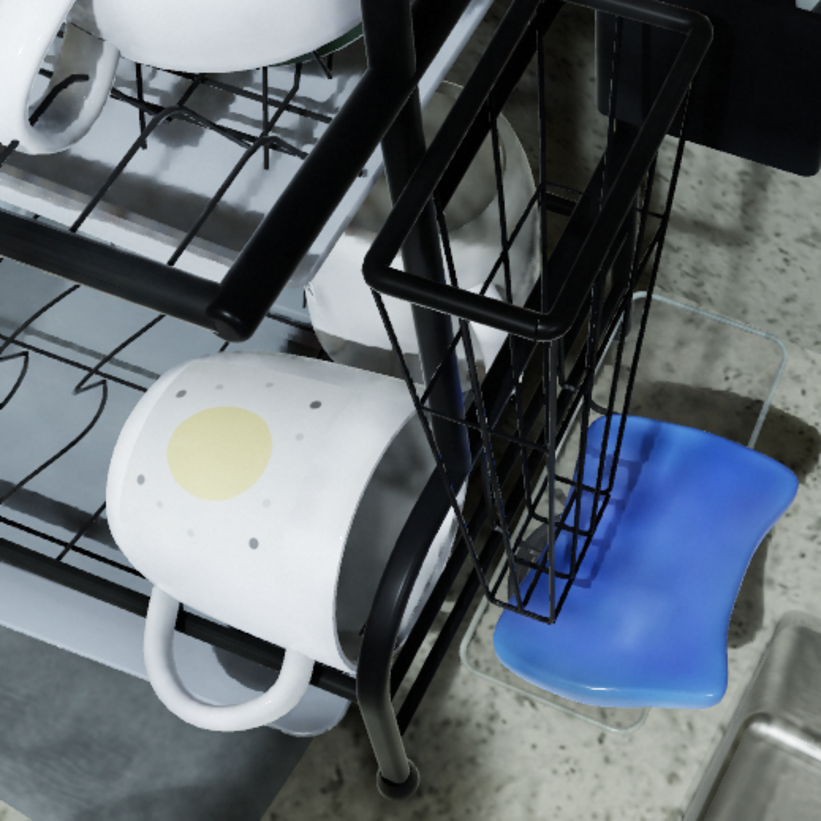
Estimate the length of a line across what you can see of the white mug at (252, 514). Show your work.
Physical size ~ 13.0 cm
Edge pixels: (175, 713), (313, 359)
Size in pixels = sqrt((313 - 175)**2 + (713 - 359)**2) = 380 px
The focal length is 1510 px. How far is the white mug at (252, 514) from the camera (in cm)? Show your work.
Depth = focal length * physical size / size in pixels = 1510 * 13.0 / 380 = 51.7 cm
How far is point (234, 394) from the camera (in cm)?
51.3
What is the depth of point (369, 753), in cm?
61.0
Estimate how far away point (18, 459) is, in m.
0.64
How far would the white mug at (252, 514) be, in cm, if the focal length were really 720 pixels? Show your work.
Depth = focal length * physical size / size in pixels = 720 * 13.0 / 380 = 24.6 cm
